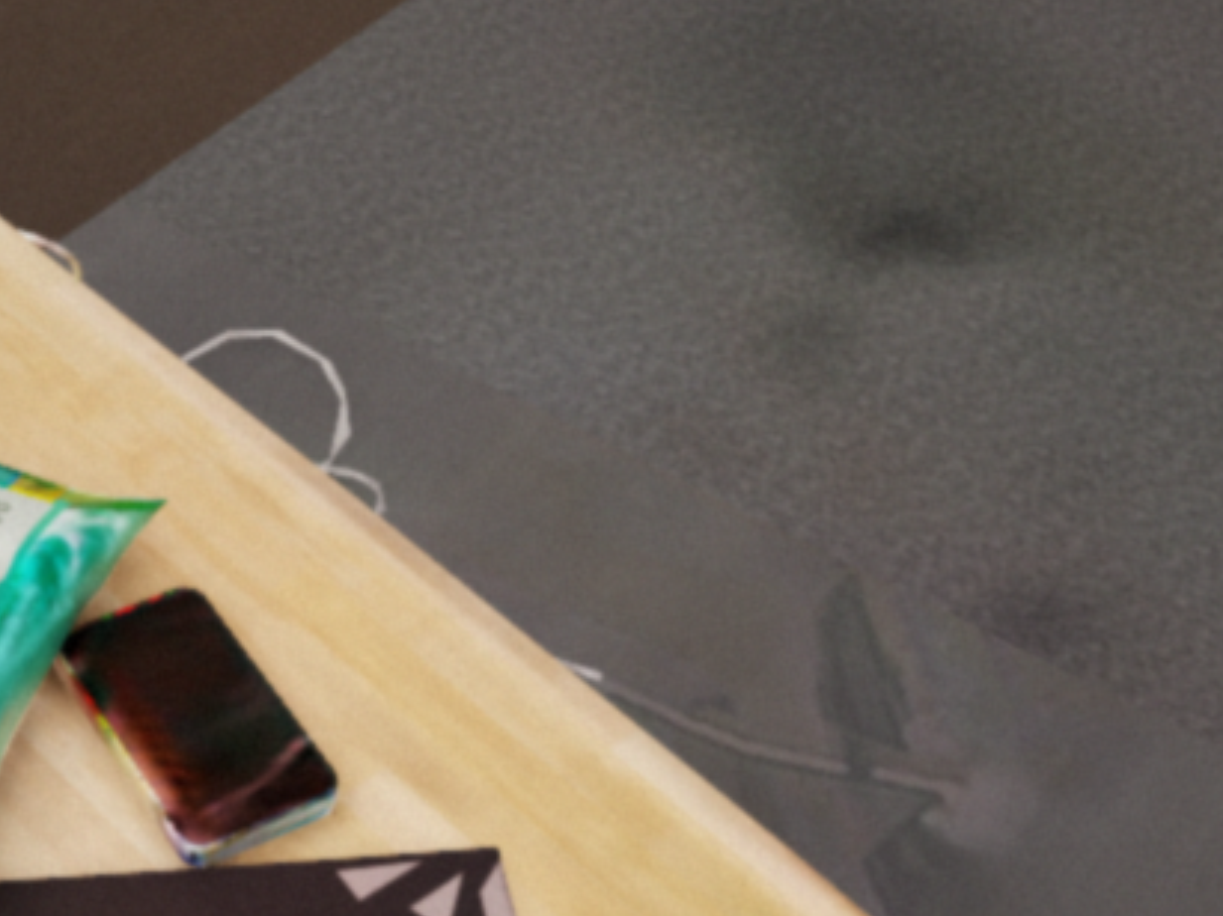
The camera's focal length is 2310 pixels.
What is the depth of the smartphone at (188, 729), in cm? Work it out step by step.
True size ≈ 7.5 cm
Edge pixels: (122, 773), (266, 678)
Size in the image = √((266 - 122)² + (773 - 678)²) = 173 px
Distance from the camera = focal length · true size / size in the image = 2310 · 7.5 / 173 = 100.1 cm
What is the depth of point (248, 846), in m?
0.941
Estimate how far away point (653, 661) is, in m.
2.341
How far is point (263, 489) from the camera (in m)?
1.100
